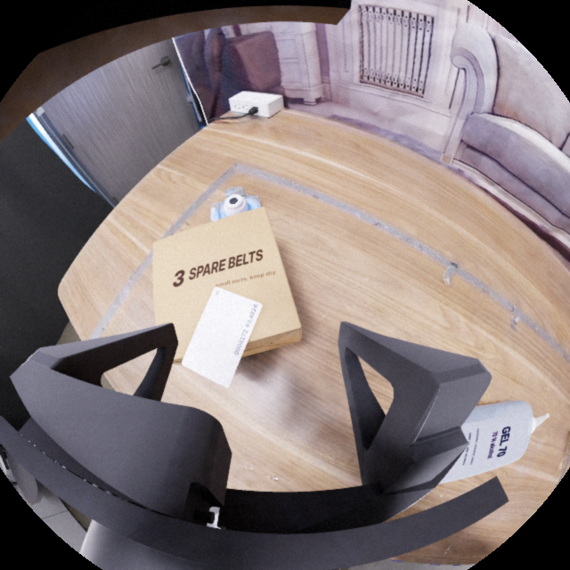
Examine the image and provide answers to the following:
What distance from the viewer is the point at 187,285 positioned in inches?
9.30

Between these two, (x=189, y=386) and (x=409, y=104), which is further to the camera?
(x=409, y=104)

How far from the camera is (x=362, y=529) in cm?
1.7

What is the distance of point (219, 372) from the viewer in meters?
0.201

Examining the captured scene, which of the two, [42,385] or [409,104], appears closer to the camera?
[42,385]

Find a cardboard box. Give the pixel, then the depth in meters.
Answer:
(233, 268), 0.240 meters

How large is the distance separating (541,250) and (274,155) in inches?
26.76

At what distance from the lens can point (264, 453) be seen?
241 mm

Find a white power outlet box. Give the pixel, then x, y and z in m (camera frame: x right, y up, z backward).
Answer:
(265, 102), at (-0.048, 0.456, -0.459)

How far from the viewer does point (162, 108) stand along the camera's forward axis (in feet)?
3.935

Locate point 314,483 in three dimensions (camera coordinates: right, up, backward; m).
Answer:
(0.038, -0.253, -0.220)

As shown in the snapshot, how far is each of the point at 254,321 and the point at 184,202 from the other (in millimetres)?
314

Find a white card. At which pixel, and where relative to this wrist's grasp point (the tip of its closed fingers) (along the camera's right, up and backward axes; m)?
(205, 358), offset (-0.060, -0.044, -0.089)

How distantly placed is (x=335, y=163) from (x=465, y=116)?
12.04 inches

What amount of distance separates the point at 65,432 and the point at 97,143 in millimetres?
1753

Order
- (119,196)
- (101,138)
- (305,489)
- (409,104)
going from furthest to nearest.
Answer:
1. (119,196)
2. (101,138)
3. (409,104)
4. (305,489)

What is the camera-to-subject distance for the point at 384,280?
31.6 cm

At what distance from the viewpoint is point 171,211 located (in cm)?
39.7

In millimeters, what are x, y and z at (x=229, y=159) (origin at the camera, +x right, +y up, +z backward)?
(-119, 268, -440)

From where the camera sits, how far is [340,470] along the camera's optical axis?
22.5 cm
